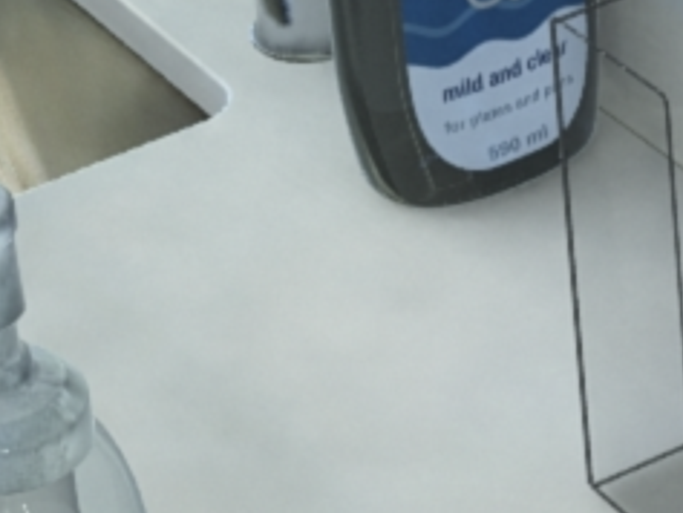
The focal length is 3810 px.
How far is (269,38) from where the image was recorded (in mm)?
1320

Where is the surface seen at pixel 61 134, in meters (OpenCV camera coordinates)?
(-0.108, -0.048, 1.476)

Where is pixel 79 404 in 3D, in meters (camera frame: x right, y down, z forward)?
(-0.064, 0.036, 0.933)

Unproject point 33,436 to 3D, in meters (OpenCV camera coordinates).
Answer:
(-0.075, 0.044, 0.923)

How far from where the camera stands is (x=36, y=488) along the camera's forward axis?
0.929 meters

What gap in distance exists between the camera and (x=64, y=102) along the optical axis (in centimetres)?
146.0

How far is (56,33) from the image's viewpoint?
1440 millimetres

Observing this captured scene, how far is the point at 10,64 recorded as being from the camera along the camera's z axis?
4.927 feet

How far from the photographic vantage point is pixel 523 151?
48.10 inches

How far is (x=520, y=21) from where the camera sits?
3.941 feet

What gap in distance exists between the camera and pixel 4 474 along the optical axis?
924 millimetres

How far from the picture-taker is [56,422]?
3.038ft
